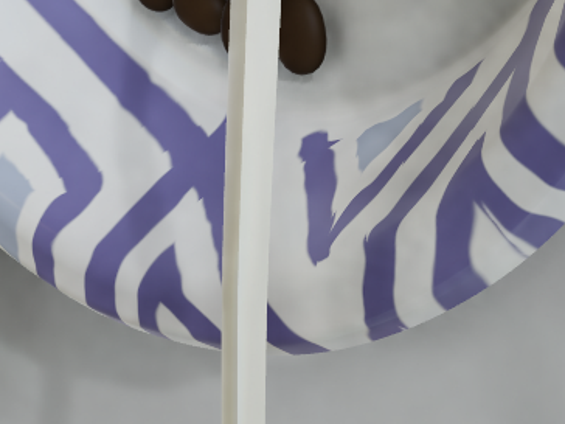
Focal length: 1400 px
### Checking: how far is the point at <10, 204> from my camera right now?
Roughly 19.2 centimetres

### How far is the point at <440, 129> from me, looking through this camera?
Roughly 16.1 centimetres

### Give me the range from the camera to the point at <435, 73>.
Roughly 17.8 centimetres

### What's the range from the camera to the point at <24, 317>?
Roughly 26.0 centimetres

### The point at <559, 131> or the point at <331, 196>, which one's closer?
The point at <559, 131>

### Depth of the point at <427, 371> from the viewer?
Roughly 20.2 centimetres

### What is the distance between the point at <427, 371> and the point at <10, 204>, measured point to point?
Roughly 6.4 centimetres

